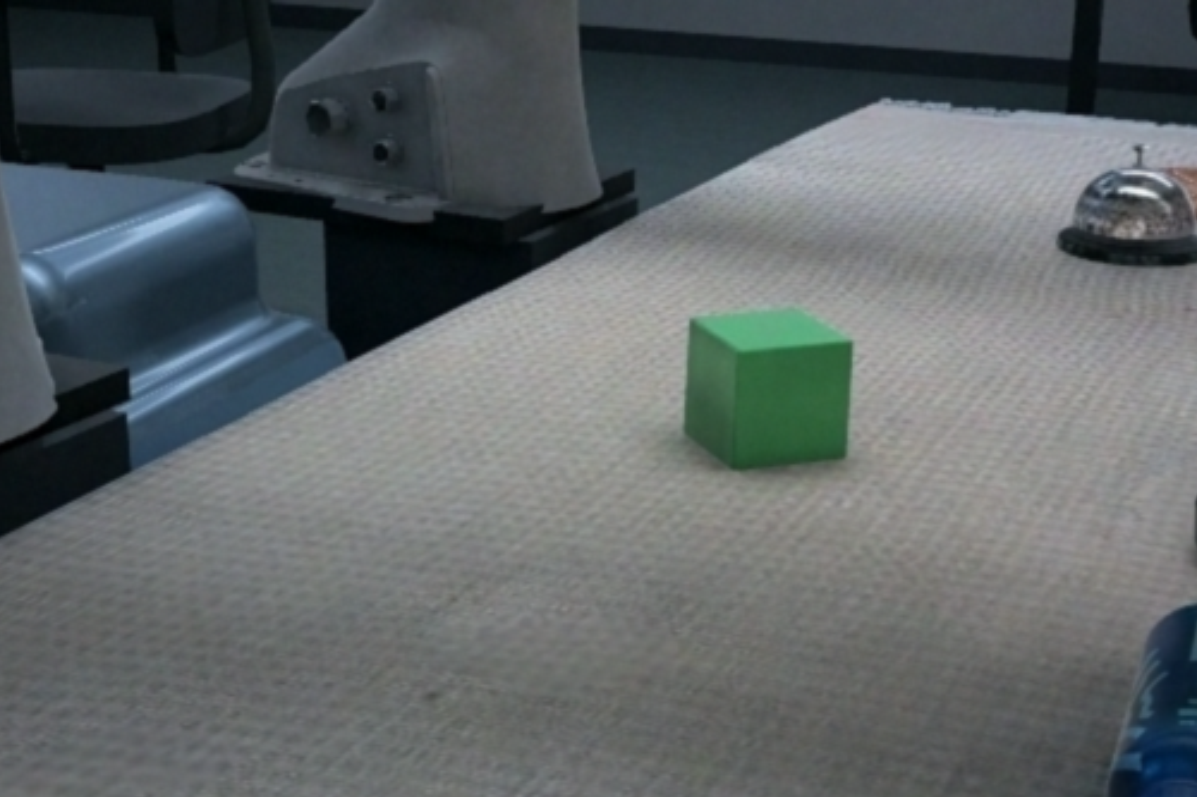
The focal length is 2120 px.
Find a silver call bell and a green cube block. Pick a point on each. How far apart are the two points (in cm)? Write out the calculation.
Silver call bell: at (1116, 207), depth ≈ 117.7 cm
Green cube block: at (779, 412), depth ≈ 83.4 cm
Gap across the image ≈ 24.2 cm
Depth gap = 117.7 - 83.4 = 34.3 cm
Straight-line distance = √(gap across the image² + depth gap²) = √(24.2² + 34.3²) = 42.0 cm
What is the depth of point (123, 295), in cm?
105.7
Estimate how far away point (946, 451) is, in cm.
86.6
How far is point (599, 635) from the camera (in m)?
0.683
